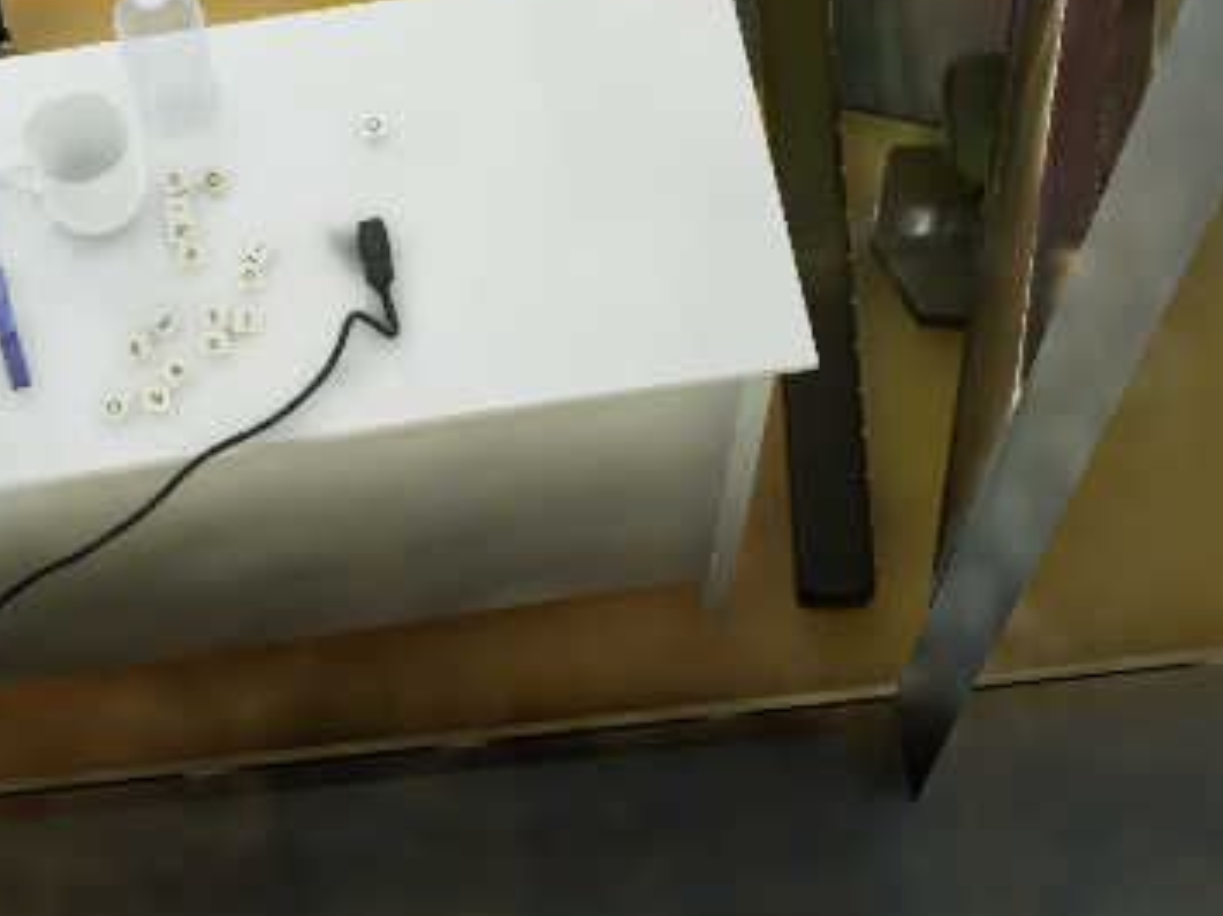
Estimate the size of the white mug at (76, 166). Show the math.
Actual span ≈ 10.8 cm
Endpoints: (27, 121), (130, 217)
Span in the image = sqrt((130 - 27)^2 + (217 - 121)^2) = 141 px
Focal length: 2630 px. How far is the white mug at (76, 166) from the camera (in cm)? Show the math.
Depth = focal length * actual span / span in the image = 2630 * 10.8 / 141 = 201.4 cm
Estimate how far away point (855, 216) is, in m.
2.654
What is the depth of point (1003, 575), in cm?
189.9
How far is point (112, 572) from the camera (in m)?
2.162
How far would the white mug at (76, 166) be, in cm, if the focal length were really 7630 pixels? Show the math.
Depth = focal length * actual span / span in the image = 7630 * 10.8 / 141 = 584.4 cm
